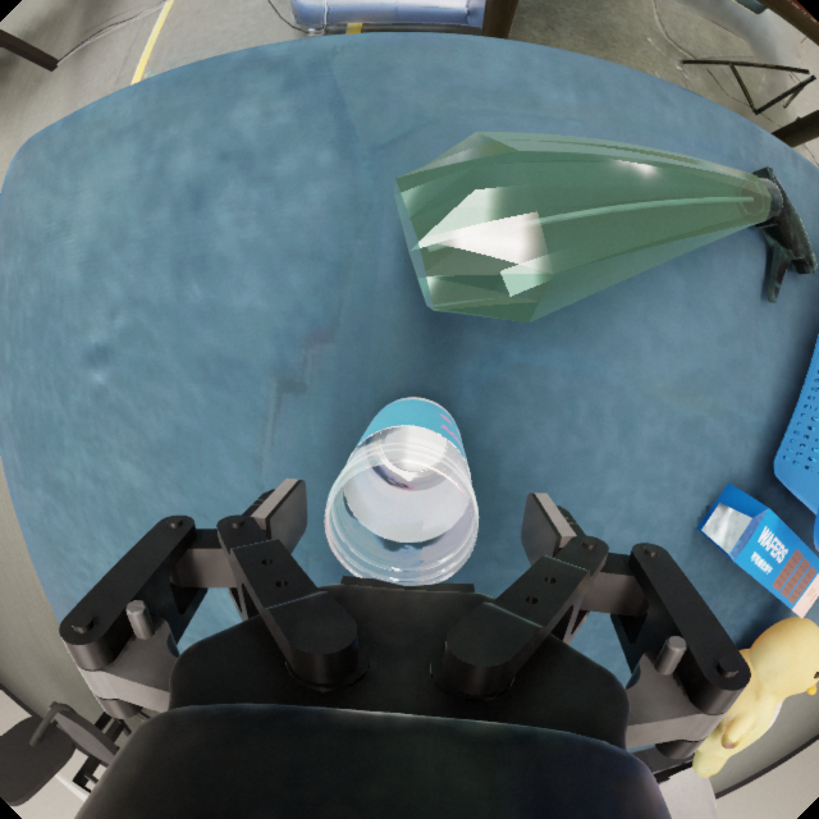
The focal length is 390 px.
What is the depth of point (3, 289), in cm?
22.5
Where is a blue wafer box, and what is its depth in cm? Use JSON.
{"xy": [754, 534], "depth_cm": 18.0}
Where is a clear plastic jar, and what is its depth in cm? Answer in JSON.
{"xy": [405, 512], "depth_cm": 19.7}
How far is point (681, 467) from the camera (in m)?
0.226
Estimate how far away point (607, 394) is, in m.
0.219
